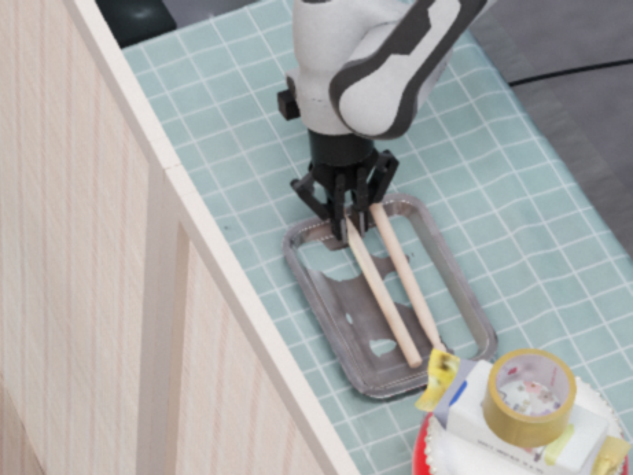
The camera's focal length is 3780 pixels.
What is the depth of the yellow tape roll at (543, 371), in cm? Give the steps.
Real size ≈ 10.7 cm
Edges: (517, 445), (541, 350)
Size in pixels = sqrt((541 - 517)^2 + (445 - 350)^2) = 98 px
Depth = focal length * real size / size in pixels = 3780 * 10.7 / 98 = 412.7 cm
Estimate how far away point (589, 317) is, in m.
4.385
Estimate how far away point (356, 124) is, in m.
4.151
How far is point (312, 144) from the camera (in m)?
4.330
